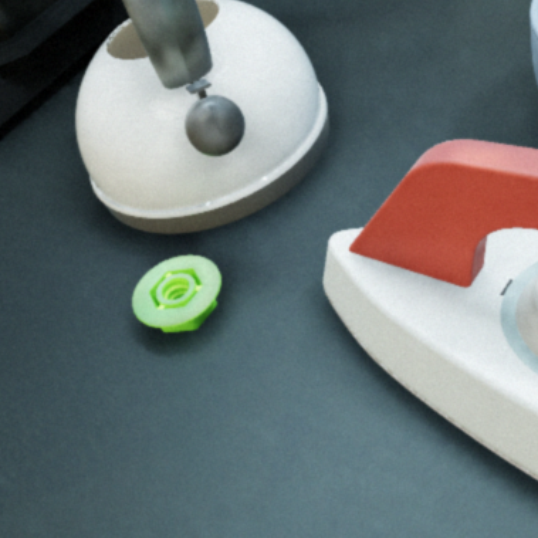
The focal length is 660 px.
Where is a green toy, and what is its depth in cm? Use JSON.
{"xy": [166, 303], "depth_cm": 25.2}
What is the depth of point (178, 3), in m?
0.24
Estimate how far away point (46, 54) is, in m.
0.42
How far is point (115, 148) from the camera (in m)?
0.28
